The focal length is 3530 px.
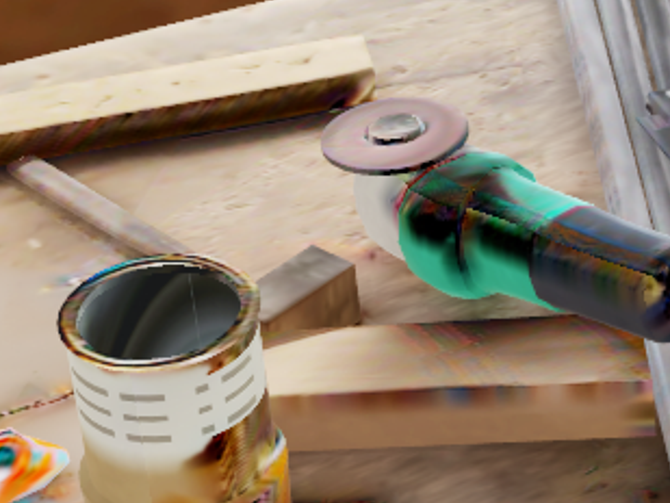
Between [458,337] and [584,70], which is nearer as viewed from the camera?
[458,337]

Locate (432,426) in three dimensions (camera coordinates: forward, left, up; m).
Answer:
(1.932, -0.053, -0.095)

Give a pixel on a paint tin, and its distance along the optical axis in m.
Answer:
[181,480], 1.830 m

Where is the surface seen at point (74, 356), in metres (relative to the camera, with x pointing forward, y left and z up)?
(1.815, 0.133, -0.054)

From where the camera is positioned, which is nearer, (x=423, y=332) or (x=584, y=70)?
(x=423, y=332)

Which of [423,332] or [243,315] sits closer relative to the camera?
[243,315]

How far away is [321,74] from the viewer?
2.234 meters

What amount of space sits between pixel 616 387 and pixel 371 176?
0.763ft

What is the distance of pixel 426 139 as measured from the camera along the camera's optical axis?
2.053 meters

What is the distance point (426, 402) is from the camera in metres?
1.924

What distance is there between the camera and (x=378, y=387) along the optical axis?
192.8 cm

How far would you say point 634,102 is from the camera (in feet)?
7.155

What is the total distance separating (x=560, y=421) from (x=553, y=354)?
38 millimetres

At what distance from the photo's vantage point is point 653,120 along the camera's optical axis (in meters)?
2.133

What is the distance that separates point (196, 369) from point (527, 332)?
0.239 meters

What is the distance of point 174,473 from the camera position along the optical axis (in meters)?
1.827

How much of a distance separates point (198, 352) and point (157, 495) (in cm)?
8.8

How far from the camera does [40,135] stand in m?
2.219
